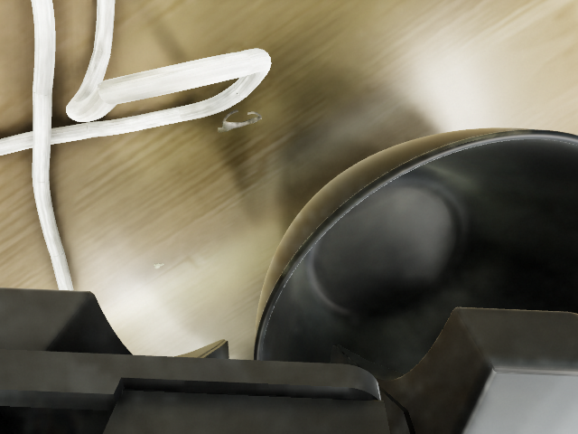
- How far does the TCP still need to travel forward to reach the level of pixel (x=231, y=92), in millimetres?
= 31
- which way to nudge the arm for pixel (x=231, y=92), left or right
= left
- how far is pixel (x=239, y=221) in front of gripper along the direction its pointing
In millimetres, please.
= 57
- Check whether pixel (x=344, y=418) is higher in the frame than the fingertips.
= no
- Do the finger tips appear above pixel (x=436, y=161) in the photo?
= no
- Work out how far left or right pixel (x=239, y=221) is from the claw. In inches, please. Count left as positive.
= 1
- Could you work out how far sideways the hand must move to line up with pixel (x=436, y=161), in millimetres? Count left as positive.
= -75
